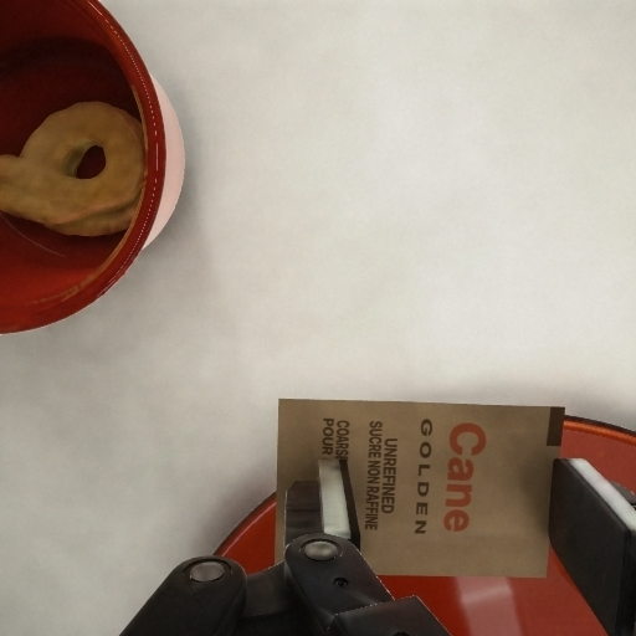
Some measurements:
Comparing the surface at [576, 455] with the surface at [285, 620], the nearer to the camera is the surface at [285, 620].
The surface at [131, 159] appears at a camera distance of 230 millimetres.
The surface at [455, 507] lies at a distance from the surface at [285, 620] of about 64 millimetres.
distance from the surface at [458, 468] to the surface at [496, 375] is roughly 112 millimetres
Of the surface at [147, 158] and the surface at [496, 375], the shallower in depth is the surface at [147, 158].
